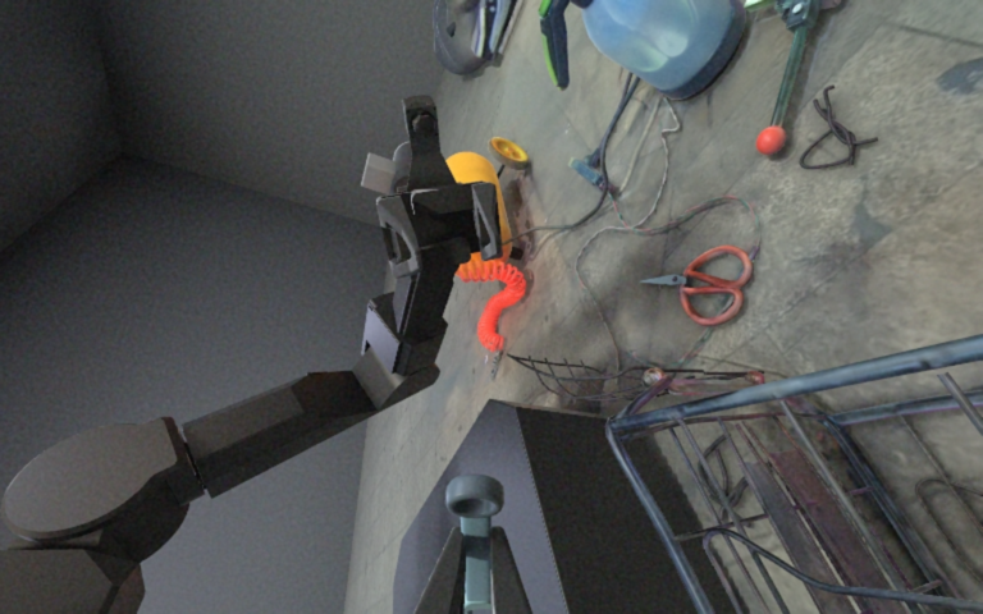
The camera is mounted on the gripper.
Operator: How far must I translate sideways so my jaws align with the wire basket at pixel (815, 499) (centimetres)?
Robot: 25.4 to the right
Operator: how far do the fingers have to go forward to get to the wire basket
Measure in centimetres.
Robot: 14.5
